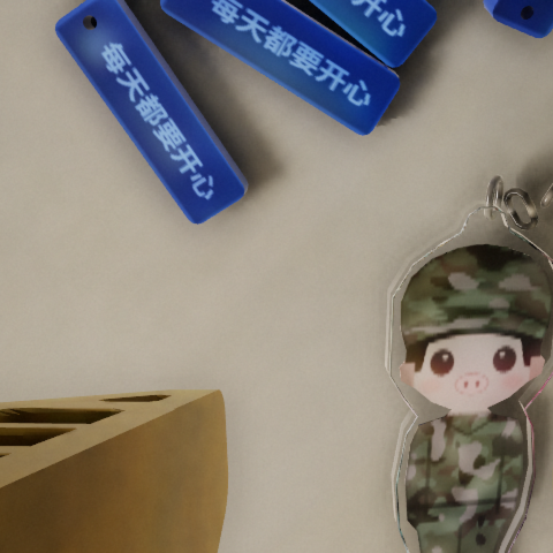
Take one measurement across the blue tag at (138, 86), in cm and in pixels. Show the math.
Real span ≈ 3.0 cm
Endpoints: (80, 3), (224, 209)
Span in pixels = sqrt((224 - 80)^2 + (209 - 3)^2) = 251 px
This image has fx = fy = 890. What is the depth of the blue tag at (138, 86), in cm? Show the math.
Depth = focal length * real span / span in pixels = 890 * 3.0 / 251 = 10.6 cm
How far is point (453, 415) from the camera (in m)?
0.120
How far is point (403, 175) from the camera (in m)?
0.115
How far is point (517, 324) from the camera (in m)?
0.117
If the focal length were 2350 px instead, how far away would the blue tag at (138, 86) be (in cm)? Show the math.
Depth = focal length * real span / span in pixels = 2350 * 3.0 / 251 = 28.1 cm
